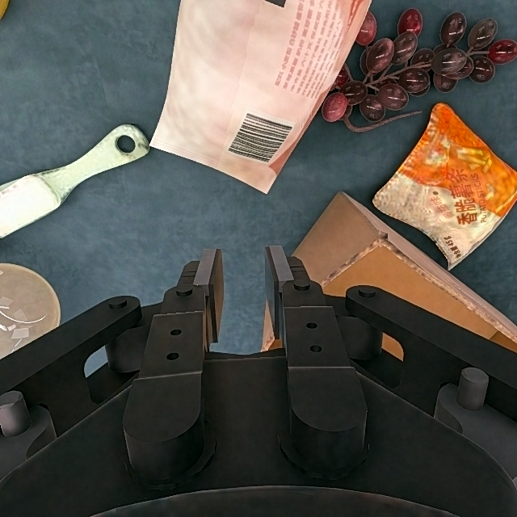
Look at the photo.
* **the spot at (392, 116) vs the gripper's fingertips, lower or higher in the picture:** Higher
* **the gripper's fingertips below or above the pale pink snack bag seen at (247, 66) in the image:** Below
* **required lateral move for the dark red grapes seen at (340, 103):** Right
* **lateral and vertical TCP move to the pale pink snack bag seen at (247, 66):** Right 0.4 cm, up 8.4 cm
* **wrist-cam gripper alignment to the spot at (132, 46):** Left 8.2 cm, up 10.6 cm
